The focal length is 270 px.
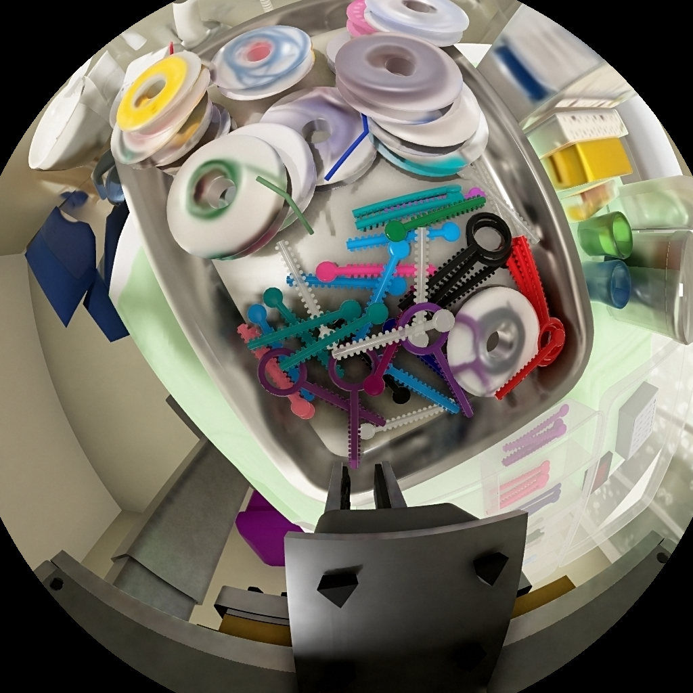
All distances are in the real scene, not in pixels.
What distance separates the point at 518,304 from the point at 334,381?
0.357 feet

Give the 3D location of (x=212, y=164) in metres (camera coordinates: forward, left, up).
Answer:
(0.084, 0.057, 0.077)

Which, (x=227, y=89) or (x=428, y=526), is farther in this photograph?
(x=227, y=89)

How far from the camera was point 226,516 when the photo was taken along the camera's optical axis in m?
0.425

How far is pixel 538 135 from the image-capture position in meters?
0.090

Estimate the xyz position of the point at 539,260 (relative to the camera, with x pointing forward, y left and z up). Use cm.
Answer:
(12.5, -11.6, 5.2)

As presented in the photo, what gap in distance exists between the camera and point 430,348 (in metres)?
0.129

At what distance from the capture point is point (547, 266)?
12.2 cm

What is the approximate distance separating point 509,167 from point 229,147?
0.143 m

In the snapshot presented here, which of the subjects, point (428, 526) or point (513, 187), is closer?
point (428, 526)

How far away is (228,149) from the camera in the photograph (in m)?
0.083

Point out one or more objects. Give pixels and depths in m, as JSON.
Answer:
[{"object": "plum ring ligature stick", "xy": [262, 364], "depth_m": 0.134}, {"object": "elastic chain spool", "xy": [246, 235], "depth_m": 0.093}, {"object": "teal ligature stick", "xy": [363, 212], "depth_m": 0.118}]

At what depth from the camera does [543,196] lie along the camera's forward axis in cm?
9.8

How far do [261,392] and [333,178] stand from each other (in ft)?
0.379

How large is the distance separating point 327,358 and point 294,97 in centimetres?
14.7

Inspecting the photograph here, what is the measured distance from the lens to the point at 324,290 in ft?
0.442

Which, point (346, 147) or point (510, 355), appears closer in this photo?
point (346, 147)

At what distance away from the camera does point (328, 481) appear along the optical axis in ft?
0.482
